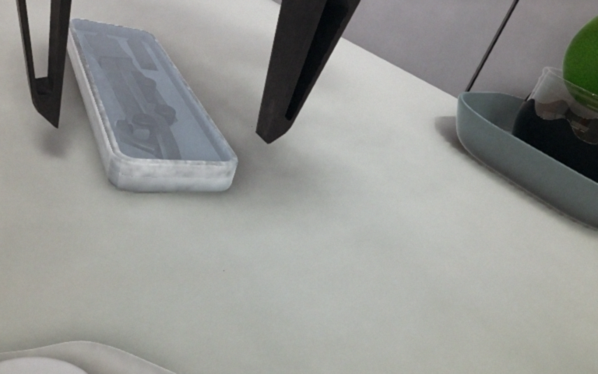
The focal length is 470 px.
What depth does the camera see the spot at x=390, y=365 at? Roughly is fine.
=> 5 inches
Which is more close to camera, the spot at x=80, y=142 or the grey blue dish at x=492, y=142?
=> the spot at x=80, y=142
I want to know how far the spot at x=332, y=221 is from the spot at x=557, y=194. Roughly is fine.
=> 6 inches
